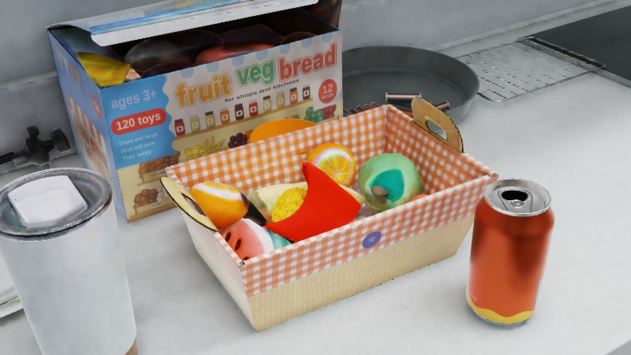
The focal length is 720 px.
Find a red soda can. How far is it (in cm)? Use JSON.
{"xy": [507, 276], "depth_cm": 59.9}
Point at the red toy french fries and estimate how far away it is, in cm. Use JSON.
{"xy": [329, 197], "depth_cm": 67.3}
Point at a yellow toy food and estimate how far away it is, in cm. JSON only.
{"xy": [287, 202], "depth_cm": 66.8}
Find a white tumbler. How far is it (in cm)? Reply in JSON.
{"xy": [72, 261], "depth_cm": 50.7}
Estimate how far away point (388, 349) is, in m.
0.617
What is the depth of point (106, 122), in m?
0.711
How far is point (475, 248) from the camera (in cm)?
61.2
